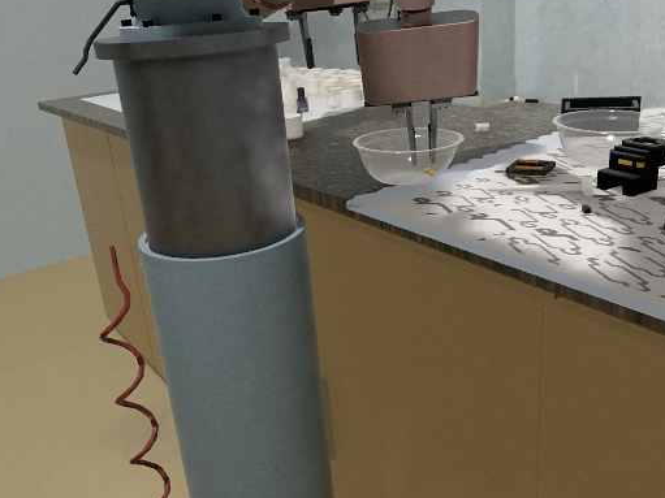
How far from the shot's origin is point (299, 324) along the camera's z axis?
2.444 feet

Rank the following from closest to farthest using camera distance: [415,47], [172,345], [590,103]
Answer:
[172,345]
[415,47]
[590,103]

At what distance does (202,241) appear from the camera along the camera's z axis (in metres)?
0.68

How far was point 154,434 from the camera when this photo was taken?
0.76 m

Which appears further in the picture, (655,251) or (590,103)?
(590,103)

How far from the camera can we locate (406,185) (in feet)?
3.15

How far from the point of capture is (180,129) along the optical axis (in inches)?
25.29

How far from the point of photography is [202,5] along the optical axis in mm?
636

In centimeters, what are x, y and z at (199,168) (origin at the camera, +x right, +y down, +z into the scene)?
(-12.1, -7.4, 65.4)

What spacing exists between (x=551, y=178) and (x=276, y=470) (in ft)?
1.67

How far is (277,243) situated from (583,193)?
0.39m

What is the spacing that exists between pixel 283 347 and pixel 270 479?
156mm

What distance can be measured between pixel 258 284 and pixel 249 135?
0.14 m

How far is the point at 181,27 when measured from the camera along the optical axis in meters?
0.62

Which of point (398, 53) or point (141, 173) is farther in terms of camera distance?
point (398, 53)

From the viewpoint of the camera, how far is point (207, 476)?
778mm

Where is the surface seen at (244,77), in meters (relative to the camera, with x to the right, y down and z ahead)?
(-0.079, -0.154, 0.644)

